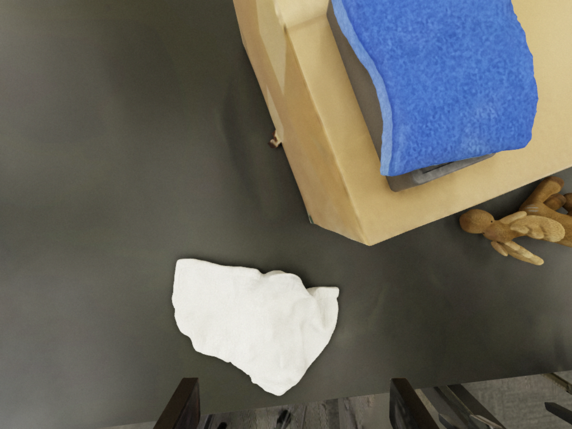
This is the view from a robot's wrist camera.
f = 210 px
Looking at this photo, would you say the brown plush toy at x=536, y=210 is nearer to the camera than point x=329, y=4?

No.

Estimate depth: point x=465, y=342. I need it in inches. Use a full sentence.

In camera coordinates, point x=465, y=342 has a depth of 16.3 in.

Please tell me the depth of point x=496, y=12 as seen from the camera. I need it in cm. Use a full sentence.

Measured from the camera, point x=496, y=12 is 9.3 cm away.

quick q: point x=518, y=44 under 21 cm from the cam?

Yes.

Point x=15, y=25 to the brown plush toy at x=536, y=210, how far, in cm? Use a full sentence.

The direct distance between point x=15, y=25 and the brown plush toy at x=536, y=210 works out to 98.4 cm.

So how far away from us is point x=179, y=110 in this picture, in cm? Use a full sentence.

The depth of point x=179, y=110 is 39.6 cm.

